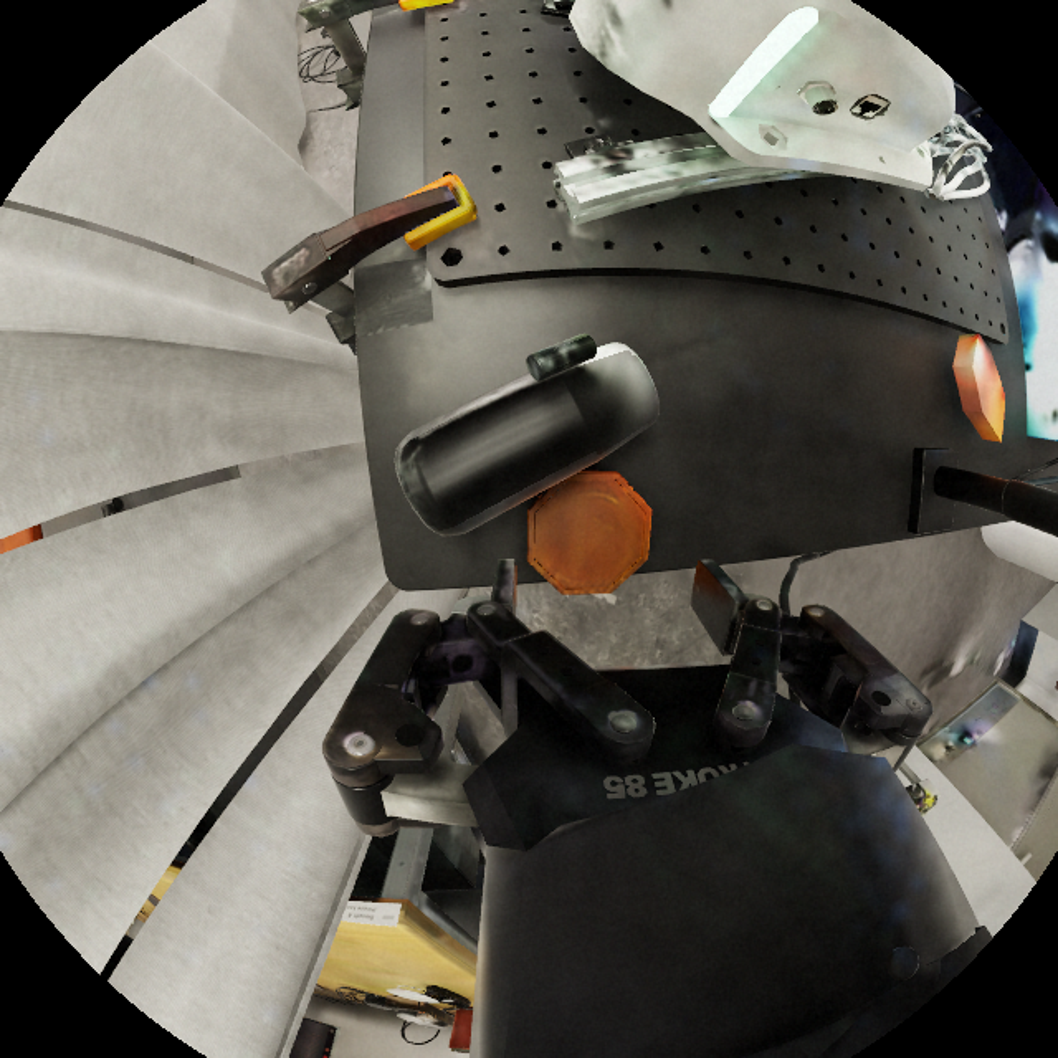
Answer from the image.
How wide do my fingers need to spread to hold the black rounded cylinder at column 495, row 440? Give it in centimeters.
approx. 4.8 cm
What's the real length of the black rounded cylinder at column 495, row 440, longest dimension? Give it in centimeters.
approx. 10.9 cm
